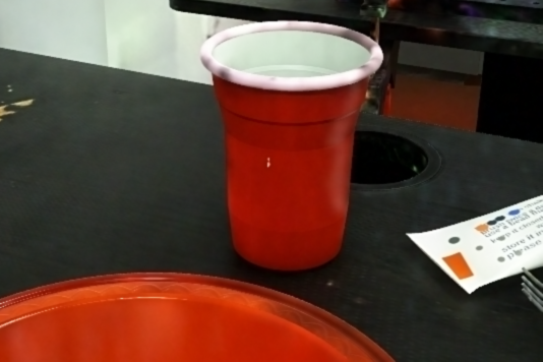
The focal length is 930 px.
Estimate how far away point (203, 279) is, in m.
0.335
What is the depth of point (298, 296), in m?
0.413
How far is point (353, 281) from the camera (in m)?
0.424
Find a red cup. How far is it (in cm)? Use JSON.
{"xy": [282, 84], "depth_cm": 37.4}
